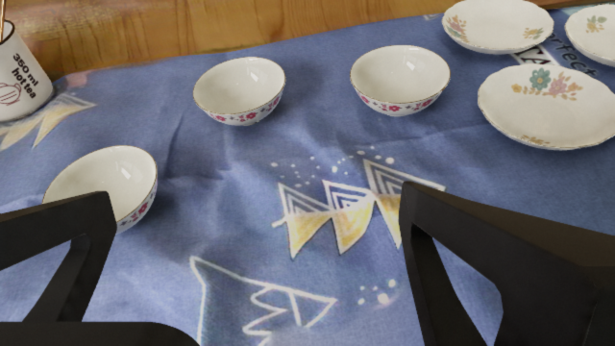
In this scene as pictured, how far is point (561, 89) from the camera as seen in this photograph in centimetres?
37.9

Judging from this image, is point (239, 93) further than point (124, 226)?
Yes

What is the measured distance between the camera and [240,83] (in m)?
0.431

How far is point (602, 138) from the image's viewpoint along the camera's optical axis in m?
0.320

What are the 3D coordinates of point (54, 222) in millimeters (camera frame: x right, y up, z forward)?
(-61, -12, 97)

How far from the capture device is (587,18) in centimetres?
44.2

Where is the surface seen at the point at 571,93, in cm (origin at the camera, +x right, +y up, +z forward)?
(24.3, 7.3, 37.4)

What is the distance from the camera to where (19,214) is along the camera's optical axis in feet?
0.289

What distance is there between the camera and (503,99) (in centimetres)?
38.2

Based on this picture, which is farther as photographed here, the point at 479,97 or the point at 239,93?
the point at 239,93

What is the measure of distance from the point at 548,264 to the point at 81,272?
0.108 metres

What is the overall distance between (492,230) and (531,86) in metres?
0.382

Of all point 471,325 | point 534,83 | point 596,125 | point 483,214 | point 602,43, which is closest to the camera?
point 483,214

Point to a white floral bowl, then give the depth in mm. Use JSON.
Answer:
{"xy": [409, 67], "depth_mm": 409}

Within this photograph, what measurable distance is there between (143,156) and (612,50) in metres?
0.470

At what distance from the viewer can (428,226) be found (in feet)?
0.320

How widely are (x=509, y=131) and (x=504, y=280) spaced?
12.91 inches

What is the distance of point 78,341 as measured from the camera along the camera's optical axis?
43mm

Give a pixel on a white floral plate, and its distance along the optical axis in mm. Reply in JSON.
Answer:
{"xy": [536, 90], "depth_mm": 385}
